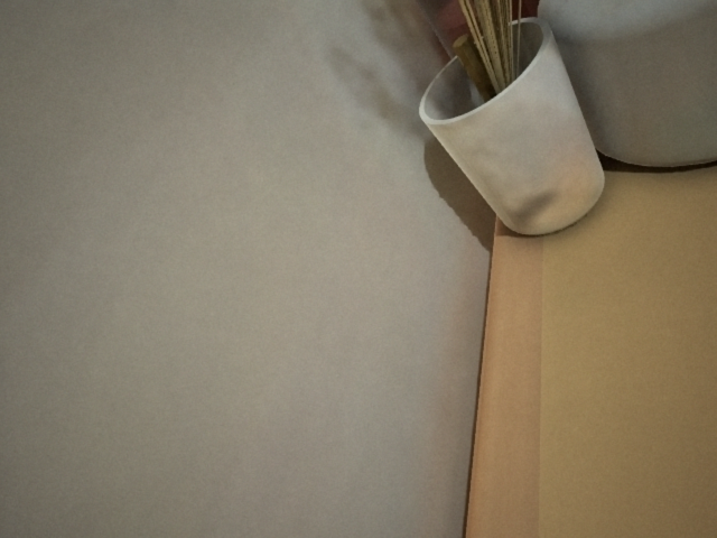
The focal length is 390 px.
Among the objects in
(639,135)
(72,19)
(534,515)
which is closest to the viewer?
(72,19)

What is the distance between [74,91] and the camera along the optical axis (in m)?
0.074

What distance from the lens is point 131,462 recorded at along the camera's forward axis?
70 millimetres

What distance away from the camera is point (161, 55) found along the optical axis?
0.089 m

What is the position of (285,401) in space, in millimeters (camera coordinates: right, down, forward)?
(-18, 32, 96)

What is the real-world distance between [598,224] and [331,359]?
4.34 inches

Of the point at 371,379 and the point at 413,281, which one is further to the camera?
the point at 413,281

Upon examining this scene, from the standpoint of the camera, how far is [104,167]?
7.6 centimetres

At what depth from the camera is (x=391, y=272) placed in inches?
5.39

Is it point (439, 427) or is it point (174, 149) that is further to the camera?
point (439, 427)

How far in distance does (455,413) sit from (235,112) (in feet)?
0.420

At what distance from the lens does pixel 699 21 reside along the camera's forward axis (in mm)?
97

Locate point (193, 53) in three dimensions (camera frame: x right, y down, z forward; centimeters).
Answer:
(-4.0, -5.2, 9.5)

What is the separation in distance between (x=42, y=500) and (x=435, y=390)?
11.3 cm

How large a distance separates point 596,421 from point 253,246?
10.7 cm

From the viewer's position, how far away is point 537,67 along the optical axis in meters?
0.111

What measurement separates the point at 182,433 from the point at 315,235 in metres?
0.060

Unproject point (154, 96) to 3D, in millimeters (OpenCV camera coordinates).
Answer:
(-45, -38, 86)

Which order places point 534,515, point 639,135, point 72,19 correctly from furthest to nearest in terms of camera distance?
point 639,135 > point 534,515 > point 72,19

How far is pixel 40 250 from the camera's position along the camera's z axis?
0.066 m

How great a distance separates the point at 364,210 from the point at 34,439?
0.328ft

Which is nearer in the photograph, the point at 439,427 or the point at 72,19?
the point at 72,19

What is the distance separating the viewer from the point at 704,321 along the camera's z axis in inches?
4.23
